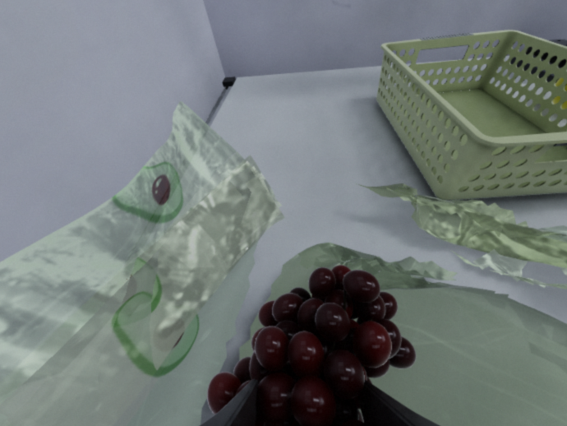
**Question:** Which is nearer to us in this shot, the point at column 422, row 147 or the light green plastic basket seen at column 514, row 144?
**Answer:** The light green plastic basket seen at column 514, row 144.

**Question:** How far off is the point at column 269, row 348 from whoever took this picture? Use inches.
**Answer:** 3.9 inches.

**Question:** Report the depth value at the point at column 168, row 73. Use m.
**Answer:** 0.345 meters.

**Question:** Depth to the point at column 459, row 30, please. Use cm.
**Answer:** 48.0 centimeters.

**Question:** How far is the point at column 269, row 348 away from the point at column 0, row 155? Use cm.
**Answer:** 22.9 centimeters.

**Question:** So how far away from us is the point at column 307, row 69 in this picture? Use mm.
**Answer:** 566 millimeters.

